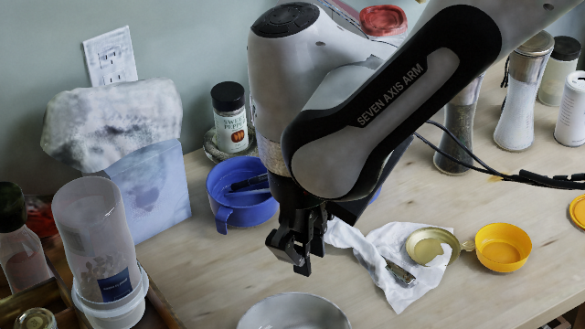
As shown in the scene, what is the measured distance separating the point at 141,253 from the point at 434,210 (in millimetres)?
420

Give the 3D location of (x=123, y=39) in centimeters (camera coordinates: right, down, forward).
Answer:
(-22.8, -16.9, 130.1)

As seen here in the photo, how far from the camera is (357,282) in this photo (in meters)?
1.28

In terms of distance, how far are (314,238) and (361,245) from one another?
157 millimetres

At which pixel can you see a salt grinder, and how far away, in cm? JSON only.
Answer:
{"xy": [532, 51], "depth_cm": 133.9}

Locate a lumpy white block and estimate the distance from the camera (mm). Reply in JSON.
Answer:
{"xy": [69, 128], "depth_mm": 1240}

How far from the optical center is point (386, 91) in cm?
80.7

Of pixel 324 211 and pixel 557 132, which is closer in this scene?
pixel 324 211

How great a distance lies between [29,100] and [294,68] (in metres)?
0.49

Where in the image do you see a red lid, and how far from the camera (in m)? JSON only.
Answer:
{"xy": [394, 25], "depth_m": 1.356}

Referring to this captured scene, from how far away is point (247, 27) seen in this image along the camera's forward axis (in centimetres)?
141.8

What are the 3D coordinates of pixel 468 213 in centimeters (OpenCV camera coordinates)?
(25.1, 7.0, 137.2)

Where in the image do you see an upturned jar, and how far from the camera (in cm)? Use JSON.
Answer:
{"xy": [101, 271], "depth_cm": 112.8}

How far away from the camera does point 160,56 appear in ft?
4.46

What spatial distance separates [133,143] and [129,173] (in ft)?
0.13

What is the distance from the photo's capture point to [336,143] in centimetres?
85.2

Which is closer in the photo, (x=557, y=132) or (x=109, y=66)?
(x=109, y=66)

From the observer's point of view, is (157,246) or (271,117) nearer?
(271,117)

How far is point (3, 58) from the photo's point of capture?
1219 millimetres

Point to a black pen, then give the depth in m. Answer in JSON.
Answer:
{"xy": [258, 181], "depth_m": 1.375}

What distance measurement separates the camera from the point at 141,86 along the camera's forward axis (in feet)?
4.08

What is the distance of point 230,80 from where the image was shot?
4.792 ft
